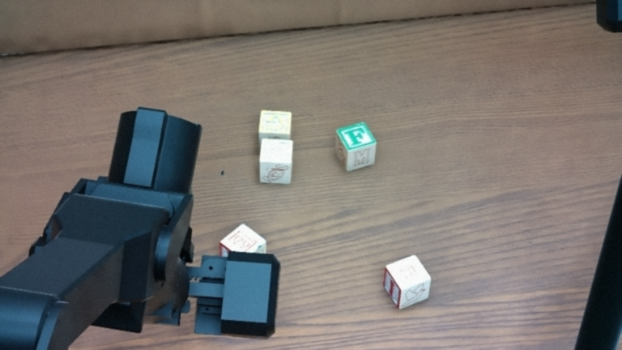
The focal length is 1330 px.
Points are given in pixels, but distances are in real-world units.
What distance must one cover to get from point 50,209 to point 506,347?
0.439m

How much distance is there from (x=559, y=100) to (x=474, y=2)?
0.498 ft

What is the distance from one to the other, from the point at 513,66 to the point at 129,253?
70.9 centimetres

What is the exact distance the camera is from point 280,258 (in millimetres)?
1214

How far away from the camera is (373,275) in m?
1.204

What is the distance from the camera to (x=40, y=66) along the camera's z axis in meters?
1.374

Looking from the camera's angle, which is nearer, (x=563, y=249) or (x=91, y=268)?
(x=91, y=268)

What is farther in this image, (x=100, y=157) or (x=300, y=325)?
(x=100, y=157)

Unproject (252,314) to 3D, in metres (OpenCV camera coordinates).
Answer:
(-0.043, 0.102, 0.971)

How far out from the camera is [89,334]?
45.34 inches

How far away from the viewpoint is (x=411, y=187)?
1.276m

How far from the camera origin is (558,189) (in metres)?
1.279

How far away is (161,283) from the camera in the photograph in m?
0.843

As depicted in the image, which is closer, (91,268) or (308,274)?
(91,268)

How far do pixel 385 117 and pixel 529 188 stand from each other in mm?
163

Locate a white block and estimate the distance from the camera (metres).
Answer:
[407,286], 1.158 metres

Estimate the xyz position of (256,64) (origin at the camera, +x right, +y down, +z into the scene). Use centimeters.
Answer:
(-5.7, -11.5, 138.5)

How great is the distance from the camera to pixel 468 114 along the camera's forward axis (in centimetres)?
134.4
